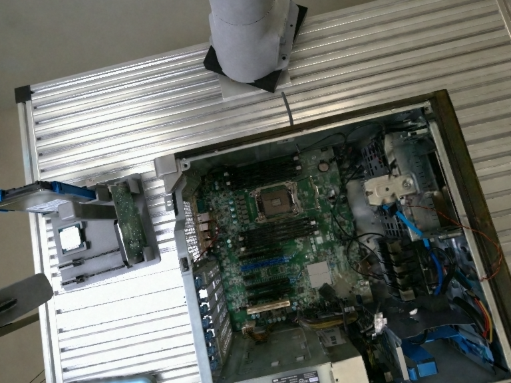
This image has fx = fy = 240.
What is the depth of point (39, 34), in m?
1.108
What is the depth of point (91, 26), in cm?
112.6
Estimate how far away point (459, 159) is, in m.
0.351
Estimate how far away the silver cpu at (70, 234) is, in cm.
53.2
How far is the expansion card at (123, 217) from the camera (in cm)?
46.8
